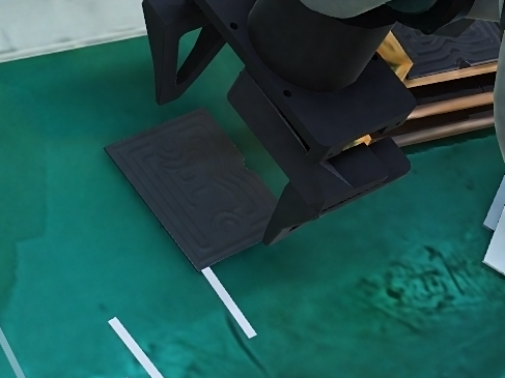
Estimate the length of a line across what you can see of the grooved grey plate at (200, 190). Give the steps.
Actual size ≈ 8.0 cm
Edge pixels: (154, 126), (246, 248)
Apparent size = √((246 - 154)² + (248 - 126)²) = 153 px
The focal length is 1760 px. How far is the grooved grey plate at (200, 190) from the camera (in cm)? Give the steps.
Distance = focal length · actual size / apparent size = 1760 · 8.0 / 153 = 92.0 cm
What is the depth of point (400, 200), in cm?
92.7
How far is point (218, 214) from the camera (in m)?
0.871
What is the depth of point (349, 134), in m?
0.768
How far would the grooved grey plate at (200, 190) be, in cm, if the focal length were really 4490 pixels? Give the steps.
Distance = focal length · actual size / apparent size = 4490 · 8.0 / 153 = 234.8 cm
